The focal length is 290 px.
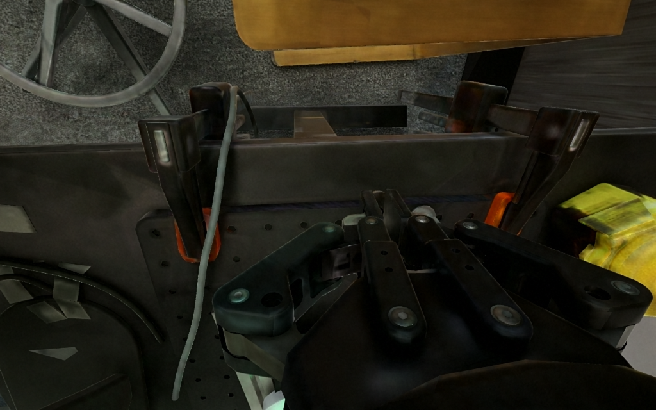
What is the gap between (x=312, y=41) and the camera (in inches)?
12.60

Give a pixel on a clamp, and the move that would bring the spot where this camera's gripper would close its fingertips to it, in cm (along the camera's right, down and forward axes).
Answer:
(485, 114), offset (10.3, -7.6, 7.3)

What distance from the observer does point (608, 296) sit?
0.273ft

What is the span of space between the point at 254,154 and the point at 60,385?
27.2cm

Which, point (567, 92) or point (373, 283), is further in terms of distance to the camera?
point (567, 92)

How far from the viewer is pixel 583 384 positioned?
3.6 cm

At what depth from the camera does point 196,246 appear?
18.9 centimetres

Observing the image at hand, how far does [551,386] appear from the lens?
1.40 inches

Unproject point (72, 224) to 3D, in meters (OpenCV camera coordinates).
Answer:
(-0.179, 0.014, 0.204)

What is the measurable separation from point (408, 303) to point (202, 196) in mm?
173

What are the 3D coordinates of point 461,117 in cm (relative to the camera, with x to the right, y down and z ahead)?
(12.2, -8.0, 26.6)

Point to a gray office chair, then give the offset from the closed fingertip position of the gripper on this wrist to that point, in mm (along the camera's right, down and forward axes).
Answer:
(64, 15), offset (-596, -407, 455)

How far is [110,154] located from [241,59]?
0.83 m

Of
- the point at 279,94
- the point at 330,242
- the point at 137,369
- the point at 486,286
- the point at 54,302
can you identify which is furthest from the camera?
the point at 279,94

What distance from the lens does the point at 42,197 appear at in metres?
0.19

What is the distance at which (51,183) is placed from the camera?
0.626ft

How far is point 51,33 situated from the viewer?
2.048 ft

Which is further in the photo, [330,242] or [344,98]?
[344,98]

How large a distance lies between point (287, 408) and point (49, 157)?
216mm
